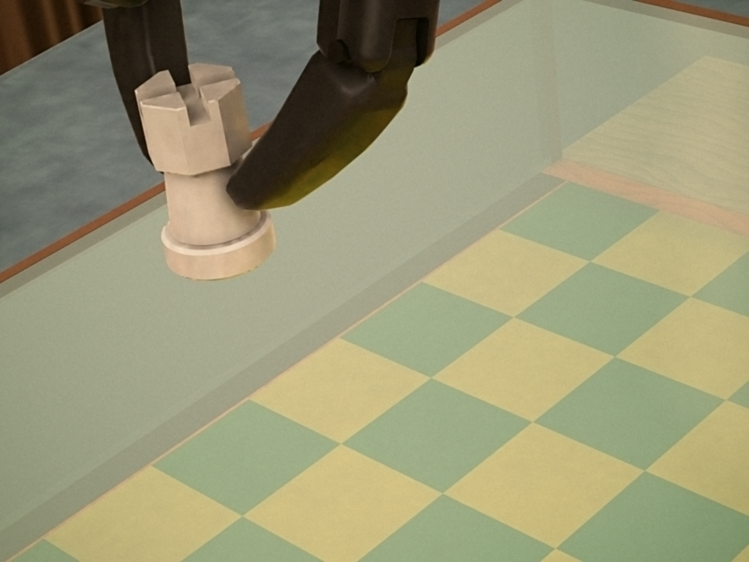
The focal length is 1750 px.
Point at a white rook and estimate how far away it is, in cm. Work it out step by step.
Location: (208, 244)
Endpoints: (184, 84), (227, 278)
Span in the image = √((227 − 184)² + (278 − 84)²) = 199 px
Real span ≈ 3.8 cm
Distance = focal length × real span ÷ span in the image = 1750 × 3.8 ÷ 199 = 33.4 cm
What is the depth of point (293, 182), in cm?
31.8
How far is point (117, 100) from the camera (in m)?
0.740
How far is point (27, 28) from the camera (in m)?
1.418
